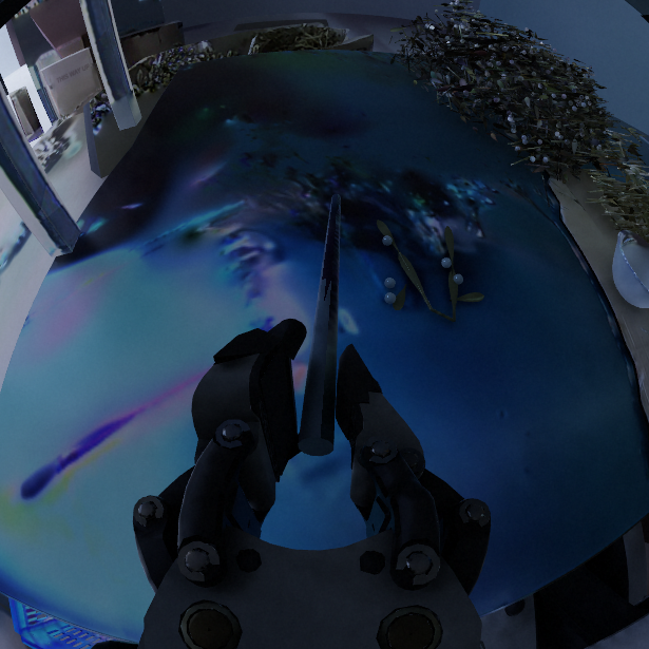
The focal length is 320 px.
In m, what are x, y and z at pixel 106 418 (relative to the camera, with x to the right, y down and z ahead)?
(-0.186, 0.080, 0.224)

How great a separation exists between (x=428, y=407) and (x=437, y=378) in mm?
27

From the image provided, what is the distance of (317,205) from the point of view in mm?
346

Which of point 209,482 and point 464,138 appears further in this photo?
point 464,138

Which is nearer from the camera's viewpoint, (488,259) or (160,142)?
(488,259)

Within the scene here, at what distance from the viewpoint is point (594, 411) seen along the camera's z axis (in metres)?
0.233

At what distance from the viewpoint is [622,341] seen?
0.888 feet

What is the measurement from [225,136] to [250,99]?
6.21 inches

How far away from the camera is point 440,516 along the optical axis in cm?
7.6

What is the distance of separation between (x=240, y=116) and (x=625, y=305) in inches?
25.71

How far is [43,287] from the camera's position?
0.288 metres

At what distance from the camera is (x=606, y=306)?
0.964ft

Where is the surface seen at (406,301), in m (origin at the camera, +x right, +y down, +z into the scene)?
(0.075, -0.021, 0.286)

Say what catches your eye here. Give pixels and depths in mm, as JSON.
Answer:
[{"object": "long thin stick", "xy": [324, 346], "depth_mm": 130}, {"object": "white bowl", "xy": [638, 285], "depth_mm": 246}]

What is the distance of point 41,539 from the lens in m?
0.161

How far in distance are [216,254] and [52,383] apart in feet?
0.711

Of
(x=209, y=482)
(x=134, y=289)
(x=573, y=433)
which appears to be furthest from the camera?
(x=134, y=289)

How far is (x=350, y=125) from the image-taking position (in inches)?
17.64
